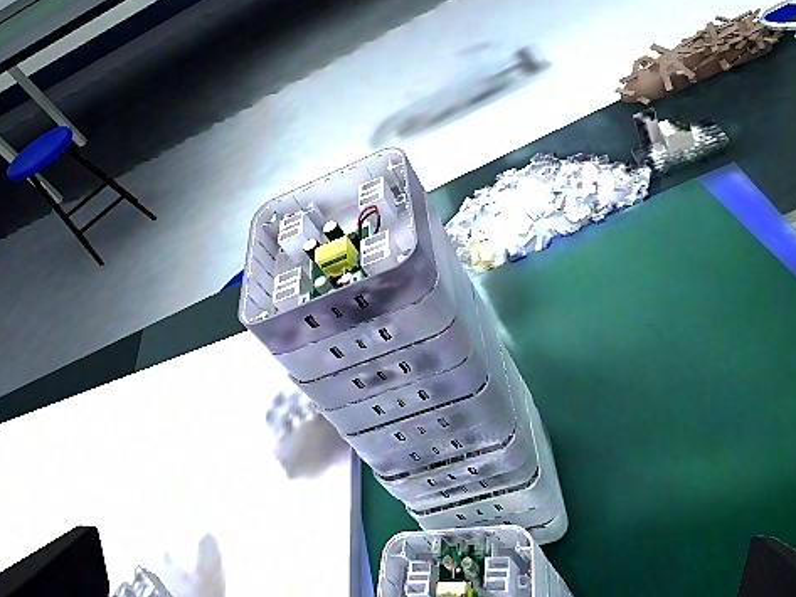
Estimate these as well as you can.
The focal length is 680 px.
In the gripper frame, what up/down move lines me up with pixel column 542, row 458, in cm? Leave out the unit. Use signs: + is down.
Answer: 19.9
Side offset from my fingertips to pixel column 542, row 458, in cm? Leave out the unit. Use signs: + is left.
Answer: -8.3
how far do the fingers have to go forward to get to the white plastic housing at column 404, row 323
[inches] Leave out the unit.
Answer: 7.9
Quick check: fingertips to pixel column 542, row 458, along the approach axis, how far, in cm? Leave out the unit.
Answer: 28.1
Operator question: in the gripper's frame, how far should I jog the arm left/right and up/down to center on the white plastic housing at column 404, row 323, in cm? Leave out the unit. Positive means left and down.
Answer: [0.5, 6.0]
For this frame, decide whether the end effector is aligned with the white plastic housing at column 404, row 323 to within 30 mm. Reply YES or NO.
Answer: NO
